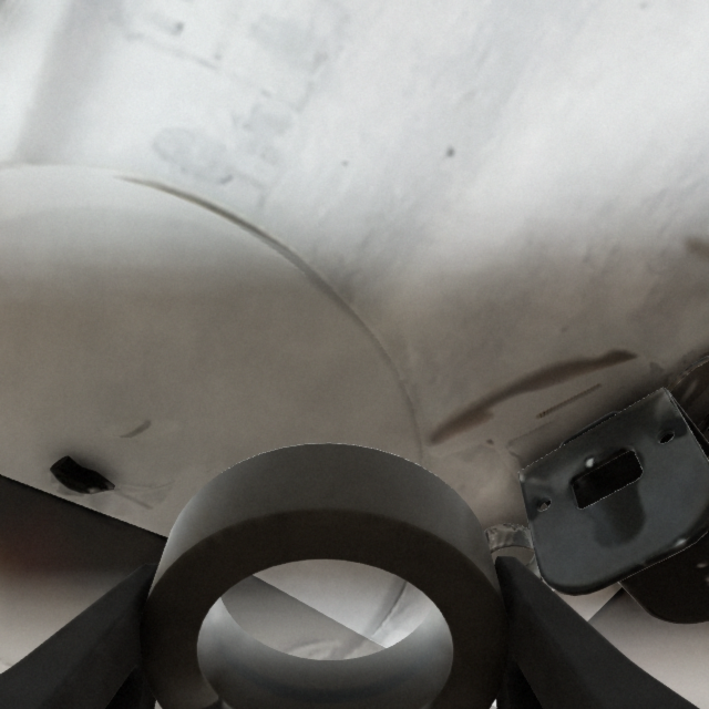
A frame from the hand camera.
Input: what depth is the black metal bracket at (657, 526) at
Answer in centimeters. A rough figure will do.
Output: The depth is 14 centimeters.
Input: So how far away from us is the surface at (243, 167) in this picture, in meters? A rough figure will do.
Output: Its depth is about 0.15 meters.
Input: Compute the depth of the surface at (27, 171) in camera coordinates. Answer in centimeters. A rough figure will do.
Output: It's 15 centimeters away.
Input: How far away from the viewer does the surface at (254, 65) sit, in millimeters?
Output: Maybe 146 millimeters.
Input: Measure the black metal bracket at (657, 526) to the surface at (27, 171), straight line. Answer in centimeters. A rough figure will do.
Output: About 15 centimeters.
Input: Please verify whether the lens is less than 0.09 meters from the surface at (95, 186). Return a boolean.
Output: False
